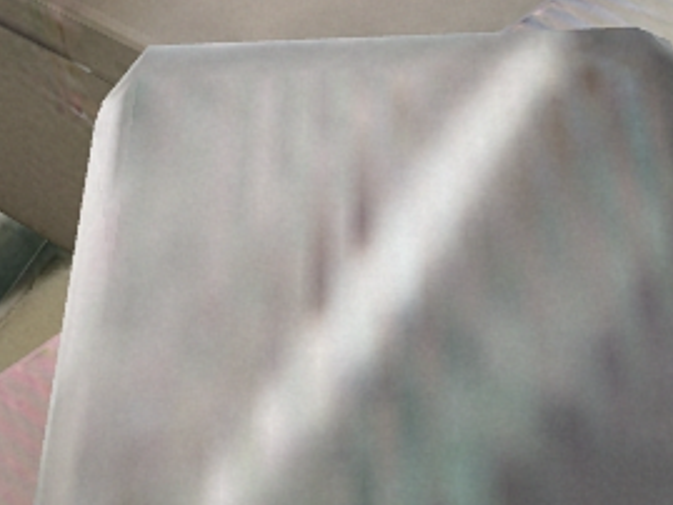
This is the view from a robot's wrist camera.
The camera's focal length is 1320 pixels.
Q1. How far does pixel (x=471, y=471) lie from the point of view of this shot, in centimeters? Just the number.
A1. 11.8

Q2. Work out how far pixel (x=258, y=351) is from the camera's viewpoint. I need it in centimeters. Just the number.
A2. 12.8

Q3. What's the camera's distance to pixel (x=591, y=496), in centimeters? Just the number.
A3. 11.6

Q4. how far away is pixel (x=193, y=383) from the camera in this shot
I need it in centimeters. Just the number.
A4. 12.6

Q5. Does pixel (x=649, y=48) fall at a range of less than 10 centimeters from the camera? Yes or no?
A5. No

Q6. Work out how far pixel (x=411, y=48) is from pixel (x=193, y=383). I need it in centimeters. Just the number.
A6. 5.2

